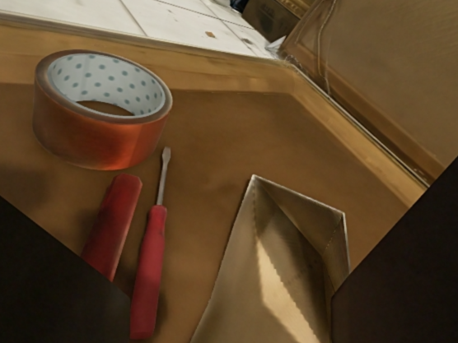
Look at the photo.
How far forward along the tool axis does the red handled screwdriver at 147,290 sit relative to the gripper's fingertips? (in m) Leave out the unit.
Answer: 0.087
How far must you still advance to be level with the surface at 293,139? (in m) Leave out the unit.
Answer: 0.341
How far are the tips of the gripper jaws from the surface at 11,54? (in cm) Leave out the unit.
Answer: 31.1
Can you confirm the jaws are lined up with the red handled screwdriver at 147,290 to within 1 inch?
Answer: no
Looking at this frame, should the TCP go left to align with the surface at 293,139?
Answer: no
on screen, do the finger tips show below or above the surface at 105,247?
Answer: below
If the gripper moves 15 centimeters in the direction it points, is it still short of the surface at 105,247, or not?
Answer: no
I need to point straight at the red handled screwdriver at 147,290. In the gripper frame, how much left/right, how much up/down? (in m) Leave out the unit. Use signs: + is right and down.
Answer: [-0.055, 0.038]
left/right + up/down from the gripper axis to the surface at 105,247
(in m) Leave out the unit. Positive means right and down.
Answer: [-0.081, 0.013]
